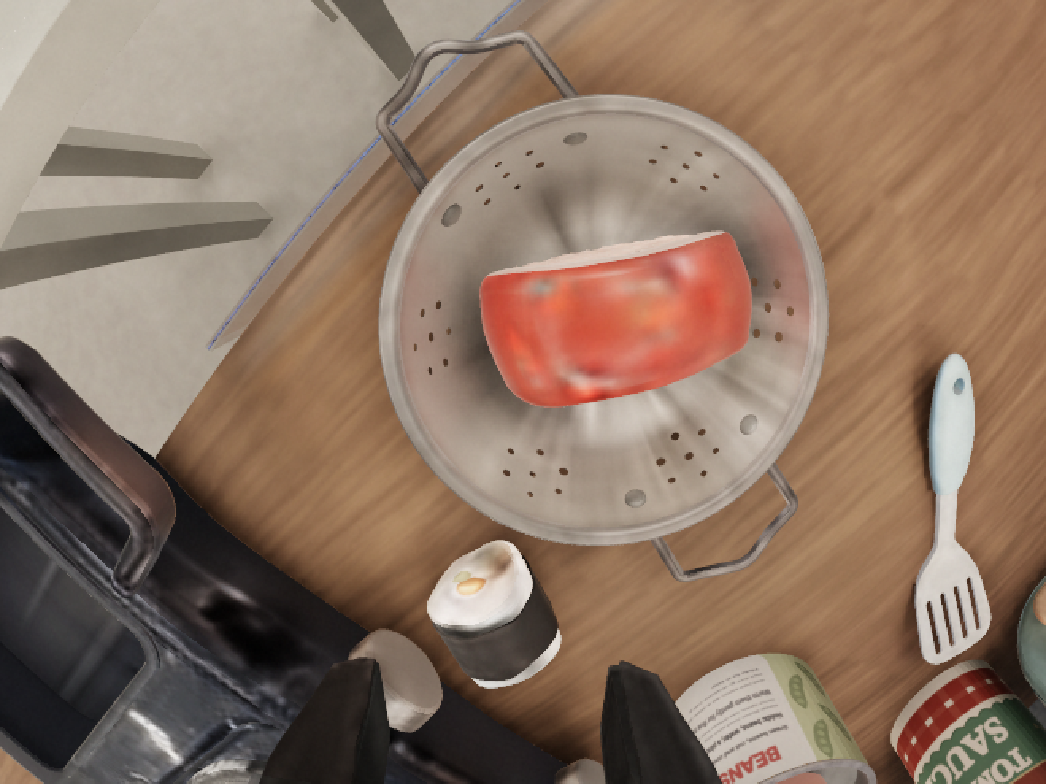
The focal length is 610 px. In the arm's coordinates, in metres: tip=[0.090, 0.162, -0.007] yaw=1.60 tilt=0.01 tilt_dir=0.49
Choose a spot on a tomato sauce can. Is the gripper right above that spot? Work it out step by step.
Tomato sauce can: pixel (953, 759)
Where the gripper would land: (492, 624)
Offset right in the image ≈ 0.184 m
Offset up in the image ≈ -0.088 m
Image right, in the arm's axes = (cos(yaw), sin(yaw)) = (cos(1.60), sin(1.60)) = (-0.029, 1.000)
Image up, in the arm's axes = (-sin(yaw), cos(yaw)) = (-1.000, -0.029)
Move = offset right * image right + offset up * image up = 0.184 * (-0.029, 1.000) + (-0.088) * (-1.000, -0.029) = (0.083, 0.187) m
Target = tip + move = (0.090, 0.162) + (0.083, 0.187) = (0.173, 0.349) m
Length of the move = sqrt(0.083^2 + 0.187^2) = 0.205 m
Lined up (within 0.02 m)? 0.205 >= 0.02, so no
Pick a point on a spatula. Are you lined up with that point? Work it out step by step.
Spatula: pixel (951, 451)
Where the gripper would land: (492, 624)
Offset right in the image ≈ 0.145 m
Offset up in the image ≈ 0.038 m
Image right, in the arm's axes = (cos(yaw), sin(yaw)) = (cos(1.60), sin(1.60)) = (-0.029, 1.000)
Image up, in the arm's axes = (-sin(yaw), cos(yaw)) = (-1.000, -0.029)
Move = offset right * image right + offset up * image up = 0.145 * (-0.029, 1.000) + 0.038 * (-1.000, -0.029) = (-0.042, 0.144) m
Target = tip + move = (0.090, 0.162) + (-0.042, 0.144) = (0.048, 0.306) m
Length of the move = sqrt((-0.042)^2 + 0.144^2) = 0.150 m
Lined up (within 0.02 m)? 0.150 >= 0.02, so no
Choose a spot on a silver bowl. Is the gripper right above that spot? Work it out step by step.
Silver bowl: pixel (465, 418)
Where the gripper would land: (492, 624)
Offset right in the image ≈ -0.006 m
Offset up in the image ≈ 0.053 m
Image right, in the arm's axes = (cos(yaw), sin(yaw)) = (cos(1.60), sin(1.60)) = (-0.029, 1.000)
Image up, in the arm's axes = (-sin(yaw), cos(yaw)) = (-1.000, -0.029)
Move = offset right * image right + offset up * image up = -0.006 * (-0.029, 1.000) + 0.053 * (-1.000, -0.029) = (-0.053, -0.008) m
Target = tip + move = (0.090, 0.162) + (-0.053, -0.008) = (0.037, 0.154) m
Length of the move = sqrt((-0.053)^2 + (-0.008)^2) = 0.054 m
Lined up (within 0.02 m)? 0.054 >= 0.02, so no
